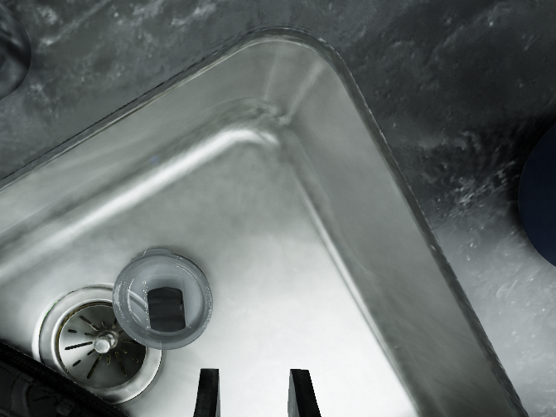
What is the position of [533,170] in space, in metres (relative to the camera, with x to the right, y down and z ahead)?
(0.123, -0.017, 0.208)

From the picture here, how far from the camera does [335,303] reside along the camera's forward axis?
363mm

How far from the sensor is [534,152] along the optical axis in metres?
0.213

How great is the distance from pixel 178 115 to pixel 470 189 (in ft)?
0.632

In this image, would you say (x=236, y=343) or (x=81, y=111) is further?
(x=236, y=343)

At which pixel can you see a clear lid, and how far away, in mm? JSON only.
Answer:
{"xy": [172, 302], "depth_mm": 338}

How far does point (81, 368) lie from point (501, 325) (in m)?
0.352

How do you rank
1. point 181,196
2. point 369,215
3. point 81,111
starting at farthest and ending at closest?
point 181,196
point 369,215
point 81,111

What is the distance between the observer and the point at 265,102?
31.4cm

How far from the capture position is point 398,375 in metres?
0.366

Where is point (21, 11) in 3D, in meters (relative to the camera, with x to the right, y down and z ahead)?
(-0.130, -0.099, 0.198)

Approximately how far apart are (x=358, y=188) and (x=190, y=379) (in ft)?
0.764

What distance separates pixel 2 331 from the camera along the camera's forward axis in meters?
0.334

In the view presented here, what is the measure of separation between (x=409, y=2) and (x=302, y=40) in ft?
0.181

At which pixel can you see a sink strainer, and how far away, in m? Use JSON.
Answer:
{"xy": [99, 356], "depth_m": 0.366}

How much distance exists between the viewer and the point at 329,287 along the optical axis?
362 mm

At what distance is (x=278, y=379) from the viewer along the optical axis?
1.177ft

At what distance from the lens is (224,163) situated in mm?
350

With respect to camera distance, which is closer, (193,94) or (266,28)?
(266,28)
